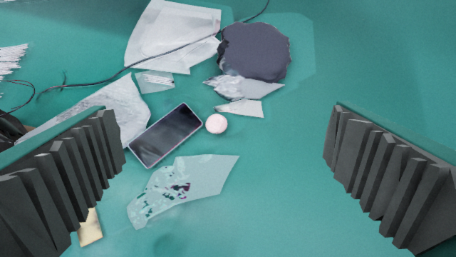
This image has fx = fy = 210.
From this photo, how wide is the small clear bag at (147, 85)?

9.1 cm

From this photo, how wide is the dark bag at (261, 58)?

19.8 cm

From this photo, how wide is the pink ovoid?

5.0 cm

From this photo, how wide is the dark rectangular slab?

7.6 cm

